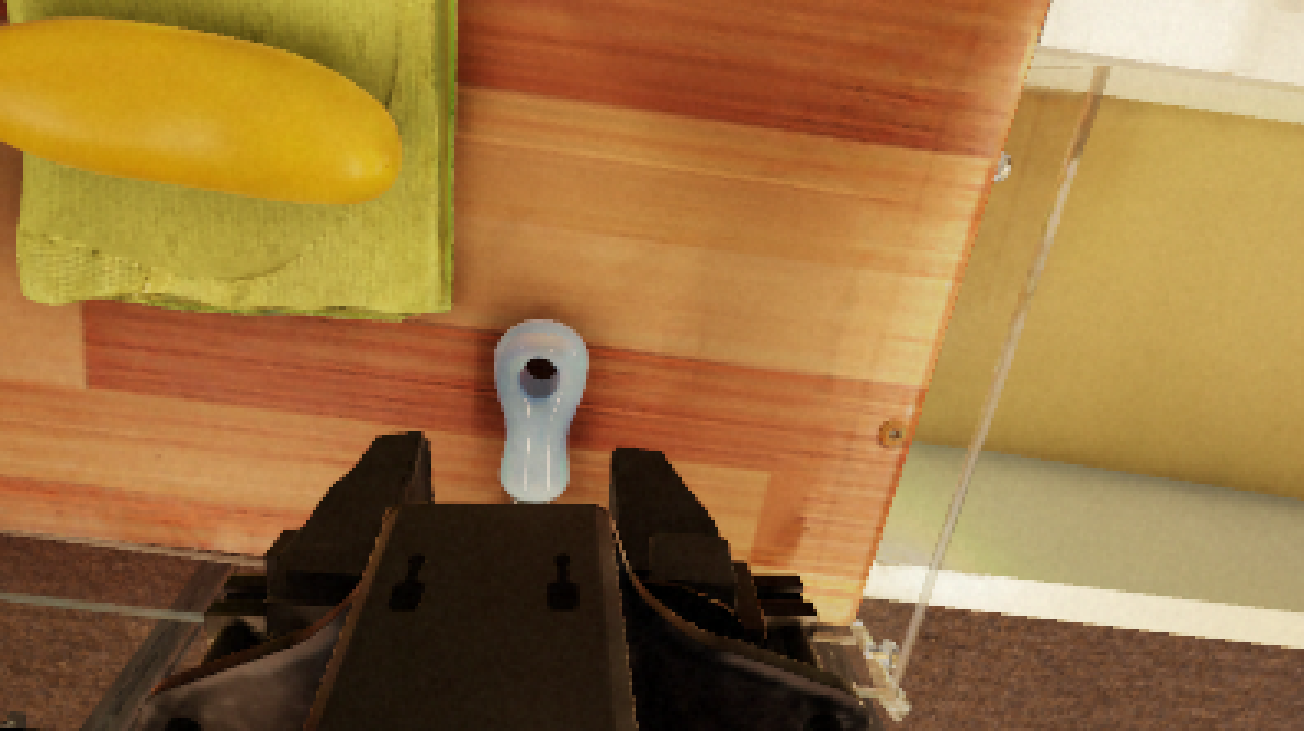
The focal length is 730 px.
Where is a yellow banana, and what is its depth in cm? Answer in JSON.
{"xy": [353, 153], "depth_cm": 13.1}
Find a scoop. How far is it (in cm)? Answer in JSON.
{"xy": [541, 413], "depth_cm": 17.2}
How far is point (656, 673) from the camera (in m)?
0.098
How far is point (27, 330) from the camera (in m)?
0.187
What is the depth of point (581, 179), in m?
0.175
